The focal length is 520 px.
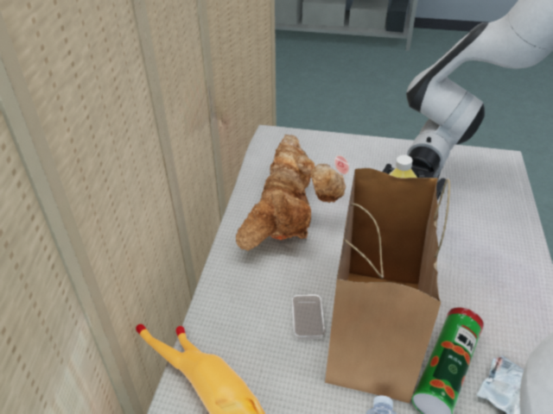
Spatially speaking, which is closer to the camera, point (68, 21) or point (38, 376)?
point (38, 376)

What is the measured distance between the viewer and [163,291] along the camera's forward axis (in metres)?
1.224

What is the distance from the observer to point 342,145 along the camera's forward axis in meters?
1.532

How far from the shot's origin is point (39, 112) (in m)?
0.635

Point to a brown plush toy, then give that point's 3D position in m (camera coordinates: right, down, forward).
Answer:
[293,174], at (0.041, -0.078, 1.250)

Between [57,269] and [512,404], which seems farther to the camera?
[512,404]

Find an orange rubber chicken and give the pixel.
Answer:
[220,381]

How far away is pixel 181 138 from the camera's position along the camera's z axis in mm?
1317

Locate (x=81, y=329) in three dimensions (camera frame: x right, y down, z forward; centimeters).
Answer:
(-29.2, 18.3, 77.5)

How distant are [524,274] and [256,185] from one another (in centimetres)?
68.3

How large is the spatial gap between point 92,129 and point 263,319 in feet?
1.635

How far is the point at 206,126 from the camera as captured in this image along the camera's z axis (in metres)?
1.597

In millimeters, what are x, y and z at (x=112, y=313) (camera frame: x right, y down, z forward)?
(-287, 187, 906)

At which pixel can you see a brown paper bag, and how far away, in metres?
(405,251), 1.054 metres

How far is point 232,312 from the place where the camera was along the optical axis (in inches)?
41.61

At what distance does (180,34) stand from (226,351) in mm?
763

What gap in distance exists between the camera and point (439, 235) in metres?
1.229

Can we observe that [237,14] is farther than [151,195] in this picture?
Yes

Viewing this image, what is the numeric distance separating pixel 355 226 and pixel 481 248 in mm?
353

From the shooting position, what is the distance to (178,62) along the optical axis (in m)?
1.258
